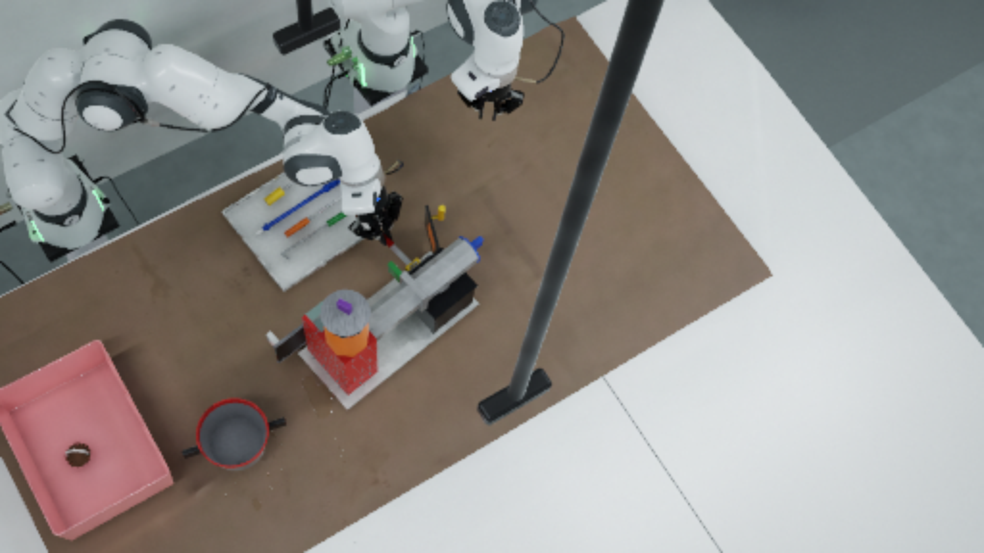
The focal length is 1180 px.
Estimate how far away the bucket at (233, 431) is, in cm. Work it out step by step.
Physical size ≈ 15.0 cm
Opposite edges: (198, 420), (263, 451)
Size in the image = √((263 - 198)² + (451 - 420)²) = 72 px
Distance from the camera = focal length × physical size / size in the image = 1180 × 15.0 / 72 = 245.8 cm
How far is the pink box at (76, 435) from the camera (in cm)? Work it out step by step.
Physical size ≈ 33.0 cm
Opposite edges: (42, 369), (117, 514)
Size in the image = √((117 - 42)² + (514 - 369)²) = 163 px
Distance from the camera = focal length × physical size / size in the image = 1180 × 33.0 / 163 = 238.9 cm
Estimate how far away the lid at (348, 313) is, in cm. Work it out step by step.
Physical size ≈ 9.0 cm
Opposite edges: (321, 313), (370, 313)
Size in the image = 370 - 321 = 49 px
Distance from the camera = focal length × physical size / size in the image = 1180 × 9.0 / 49 = 216.7 cm
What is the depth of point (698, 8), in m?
2.92
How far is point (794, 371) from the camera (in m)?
2.56
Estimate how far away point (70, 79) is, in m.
2.12
